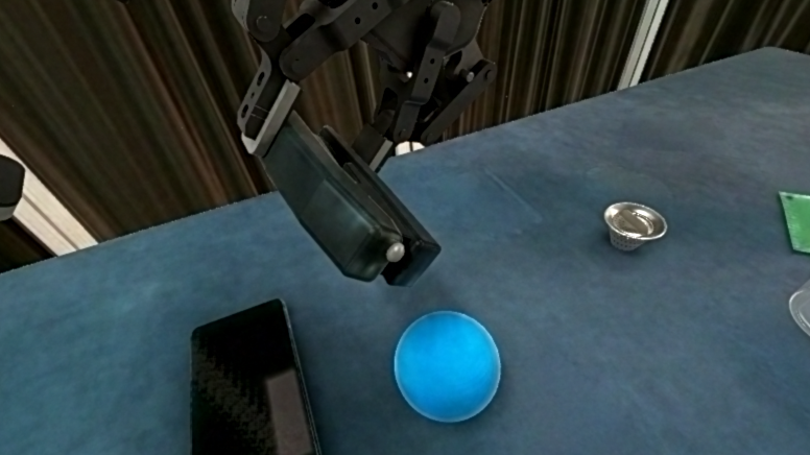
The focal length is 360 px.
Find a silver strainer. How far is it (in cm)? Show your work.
Location: (629, 218)
Edges: (609, 233), (655, 211)
Apparent size = sqrt((655 - 609)^2 + (233 - 211)^2) = 51 px
True size ≈ 4.2 cm
Distance = focal length * true size / apparent size = 360 * 4.2 / 51 = 29.6 cm
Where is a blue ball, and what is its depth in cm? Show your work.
Location: (449, 383)
Edges: (447, 311), (447, 421)
Apparent size = 421 - 311 = 110 px
True size ≈ 6.0 cm
Distance = focal length * true size / apparent size = 360 * 6.0 / 110 = 19.6 cm
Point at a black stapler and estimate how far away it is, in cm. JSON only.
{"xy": [384, 241], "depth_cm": 13.0}
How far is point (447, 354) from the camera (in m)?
0.19
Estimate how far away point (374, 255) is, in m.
0.13
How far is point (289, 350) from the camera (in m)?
0.26
